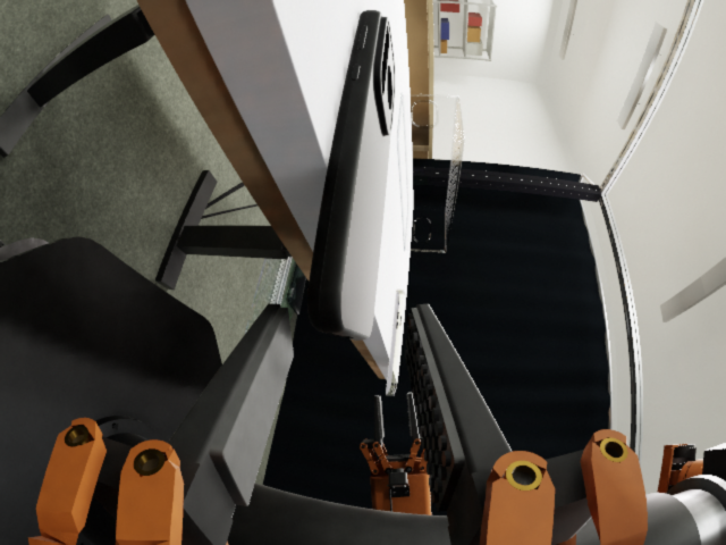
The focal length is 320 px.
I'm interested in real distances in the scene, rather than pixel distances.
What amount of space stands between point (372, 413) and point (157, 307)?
1.468m

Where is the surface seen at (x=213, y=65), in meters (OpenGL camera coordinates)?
(-0.044, 0.061, -0.074)

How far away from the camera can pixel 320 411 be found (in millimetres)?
1641

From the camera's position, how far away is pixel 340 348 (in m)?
1.773

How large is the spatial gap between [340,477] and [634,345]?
160.8cm

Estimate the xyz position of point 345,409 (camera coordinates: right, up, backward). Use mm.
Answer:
(-94, -733, -1624)

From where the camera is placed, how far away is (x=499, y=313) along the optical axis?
1.665 m

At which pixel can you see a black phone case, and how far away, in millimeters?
[363,196], 119 millimeters

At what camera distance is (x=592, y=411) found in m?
1.299

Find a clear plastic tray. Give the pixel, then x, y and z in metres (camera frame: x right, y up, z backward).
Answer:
(435, 181), at (0.089, 0.112, -0.379)

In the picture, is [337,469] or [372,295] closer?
[372,295]

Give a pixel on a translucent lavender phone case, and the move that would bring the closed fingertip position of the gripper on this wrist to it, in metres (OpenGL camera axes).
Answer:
(396, 330), offset (0.049, -0.057, -0.310)

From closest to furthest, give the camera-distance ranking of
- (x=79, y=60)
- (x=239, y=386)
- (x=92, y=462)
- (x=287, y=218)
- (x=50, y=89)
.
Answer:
(x=92, y=462), (x=239, y=386), (x=287, y=218), (x=79, y=60), (x=50, y=89)

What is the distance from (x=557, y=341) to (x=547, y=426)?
1.544 feet

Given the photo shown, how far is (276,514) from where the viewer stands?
0.193 meters

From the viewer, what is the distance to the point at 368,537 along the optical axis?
7.01 inches

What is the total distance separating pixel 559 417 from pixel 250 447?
5.951 feet

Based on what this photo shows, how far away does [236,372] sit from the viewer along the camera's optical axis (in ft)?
0.230

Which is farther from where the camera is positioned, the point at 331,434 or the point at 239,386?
the point at 331,434

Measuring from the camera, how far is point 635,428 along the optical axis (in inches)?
38.37
